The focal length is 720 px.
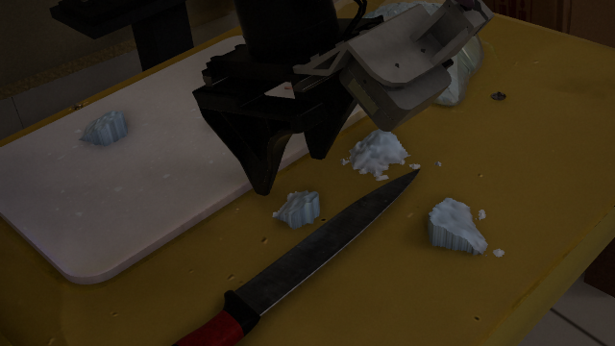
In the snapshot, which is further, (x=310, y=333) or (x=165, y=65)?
(x=165, y=65)

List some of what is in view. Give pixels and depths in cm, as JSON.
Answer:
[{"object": "knife", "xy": [229, 330], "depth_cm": 42.5}]

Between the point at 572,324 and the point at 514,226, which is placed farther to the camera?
the point at 572,324

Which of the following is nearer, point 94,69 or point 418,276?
point 418,276

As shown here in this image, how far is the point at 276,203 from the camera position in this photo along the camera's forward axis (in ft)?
1.768

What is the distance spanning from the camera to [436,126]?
0.603 m

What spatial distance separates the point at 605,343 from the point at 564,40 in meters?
0.297

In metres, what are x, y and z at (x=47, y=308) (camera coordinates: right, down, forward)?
(-0.170, 0.088, 0.472)

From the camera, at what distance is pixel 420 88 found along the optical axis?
0.359 metres

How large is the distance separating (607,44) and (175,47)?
653mm

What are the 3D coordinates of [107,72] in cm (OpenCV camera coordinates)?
(-30.5, -15.3, 109.8)

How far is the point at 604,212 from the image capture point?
501mm

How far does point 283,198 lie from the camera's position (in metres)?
0.543

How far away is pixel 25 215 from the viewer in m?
0.539

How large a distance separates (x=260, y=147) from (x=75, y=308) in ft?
0.527

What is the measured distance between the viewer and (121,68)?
3.642 ft

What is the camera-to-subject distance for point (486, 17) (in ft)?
1.160

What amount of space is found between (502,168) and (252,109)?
0.230 meters
